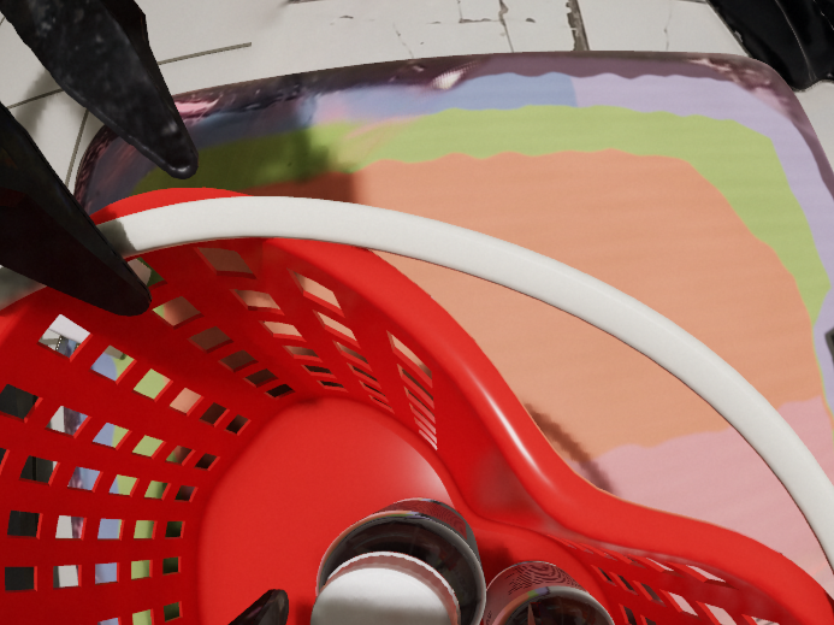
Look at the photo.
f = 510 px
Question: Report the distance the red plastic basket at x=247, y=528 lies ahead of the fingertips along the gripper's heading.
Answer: 79 mm.

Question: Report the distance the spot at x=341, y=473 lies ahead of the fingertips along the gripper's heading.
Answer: 92 mm.

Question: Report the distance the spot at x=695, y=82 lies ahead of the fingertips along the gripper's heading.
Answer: 196 mm.

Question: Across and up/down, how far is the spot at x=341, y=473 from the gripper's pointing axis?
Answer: 35 mm to the left and 24 mm down.

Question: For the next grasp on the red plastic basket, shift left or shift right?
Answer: Left.

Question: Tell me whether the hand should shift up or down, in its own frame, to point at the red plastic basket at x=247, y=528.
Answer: Down.

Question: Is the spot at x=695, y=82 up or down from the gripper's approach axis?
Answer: Up.

